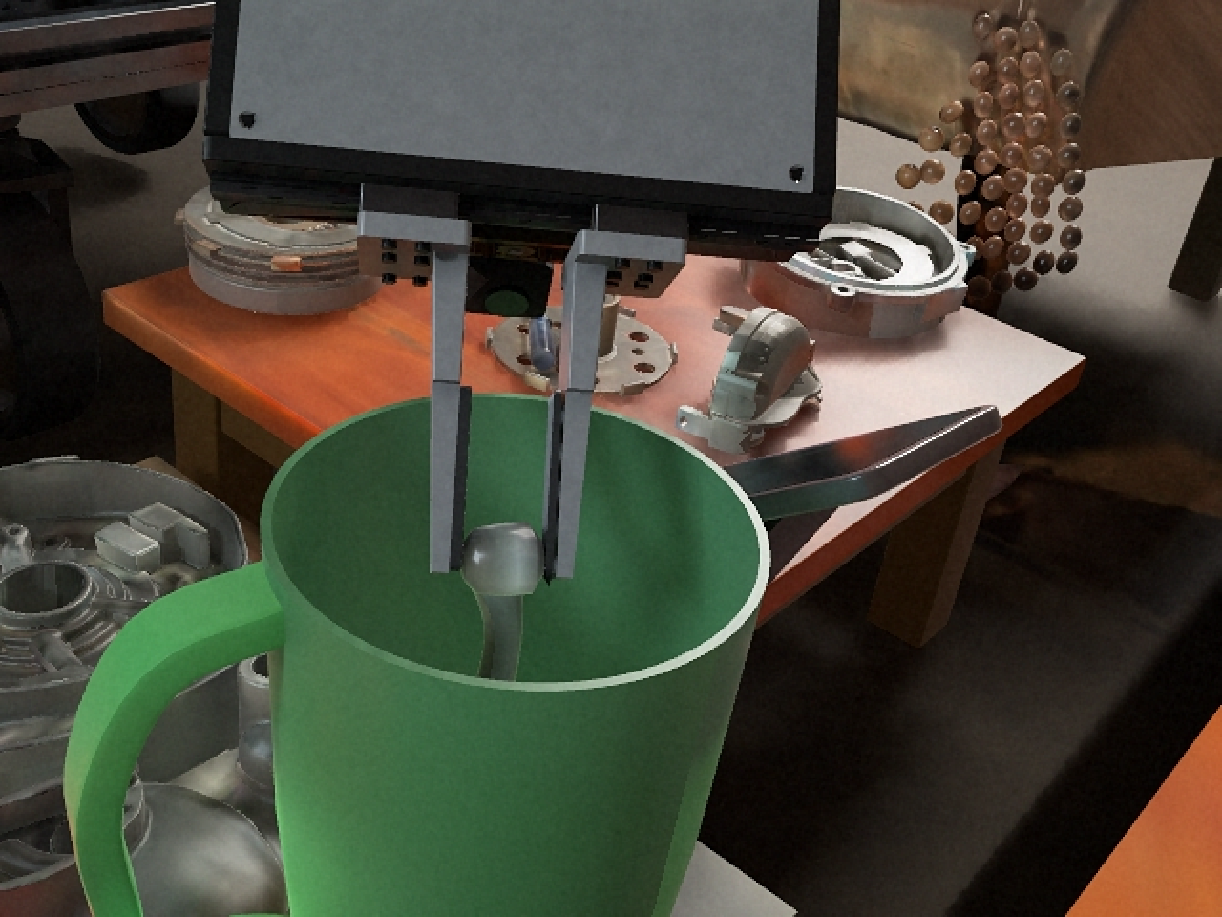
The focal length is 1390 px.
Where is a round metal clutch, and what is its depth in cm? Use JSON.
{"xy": [245, 228], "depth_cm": 65.6}
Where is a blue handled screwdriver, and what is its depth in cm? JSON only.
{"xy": [541, 339], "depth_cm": 64.2}
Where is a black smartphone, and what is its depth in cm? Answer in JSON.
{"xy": [894, 446], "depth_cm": 42.7}
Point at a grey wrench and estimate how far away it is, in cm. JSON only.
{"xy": [514, 566], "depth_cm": 33.4}
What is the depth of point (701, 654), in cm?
30.3
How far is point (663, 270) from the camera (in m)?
0.347
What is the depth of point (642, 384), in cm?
63.6
